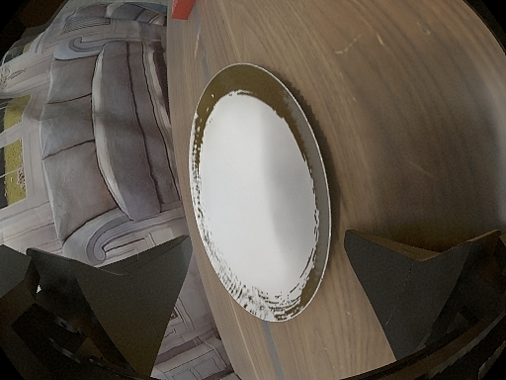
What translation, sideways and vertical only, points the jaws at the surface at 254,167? Left by 0.8 centimeters, up by 3.0 centimeters.
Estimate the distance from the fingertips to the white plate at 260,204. Approx. 7.2 centimeters.
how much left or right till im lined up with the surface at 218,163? Left by 5.0 centimeters.
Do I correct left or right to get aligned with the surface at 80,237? Left.
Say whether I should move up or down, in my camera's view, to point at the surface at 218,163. Up.
